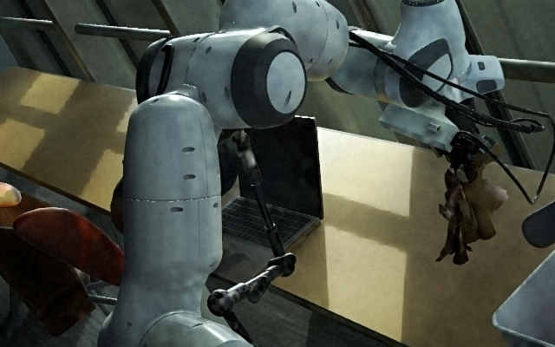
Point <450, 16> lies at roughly 5.1 feet from the camera.
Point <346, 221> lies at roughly 7.2 feet from the camera.
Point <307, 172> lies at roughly 7.3 feet from the camera.
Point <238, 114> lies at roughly 3.9 feet from the camera.
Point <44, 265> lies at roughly 10.9 feet from the camera.
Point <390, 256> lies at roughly 6.6 feet from the camera.
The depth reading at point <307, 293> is 6.6 feet.
